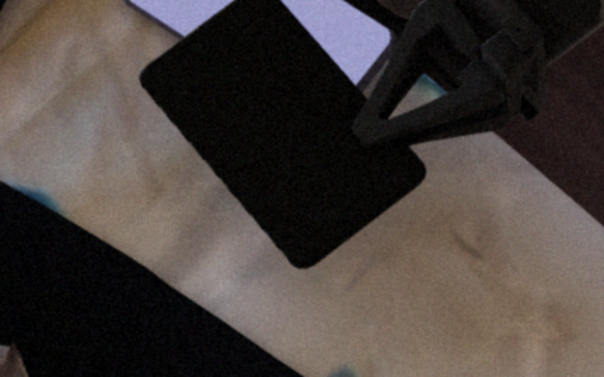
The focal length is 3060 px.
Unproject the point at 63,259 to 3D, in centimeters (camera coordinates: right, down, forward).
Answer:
(-13.1, 3.9, 168.6)

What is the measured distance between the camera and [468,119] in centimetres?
164.4

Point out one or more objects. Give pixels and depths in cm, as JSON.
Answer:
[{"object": "black phone", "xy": [248, 74], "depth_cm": 165.4}]

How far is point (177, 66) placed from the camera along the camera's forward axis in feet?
5.445

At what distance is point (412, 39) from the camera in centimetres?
163.4

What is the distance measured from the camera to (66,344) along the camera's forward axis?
5.470 ft

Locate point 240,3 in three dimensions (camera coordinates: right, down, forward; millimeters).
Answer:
(-34, -101, 1671)

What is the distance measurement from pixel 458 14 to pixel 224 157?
14.6 cm

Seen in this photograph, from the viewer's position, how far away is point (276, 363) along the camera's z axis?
5.437 ft

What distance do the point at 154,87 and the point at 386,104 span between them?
126 mm

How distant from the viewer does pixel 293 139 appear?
163.7cm

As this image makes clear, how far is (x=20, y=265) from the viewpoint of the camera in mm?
1687

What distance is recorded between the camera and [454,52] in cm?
163.3

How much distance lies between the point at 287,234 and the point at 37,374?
162 millimetres

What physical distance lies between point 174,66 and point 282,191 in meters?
0.095
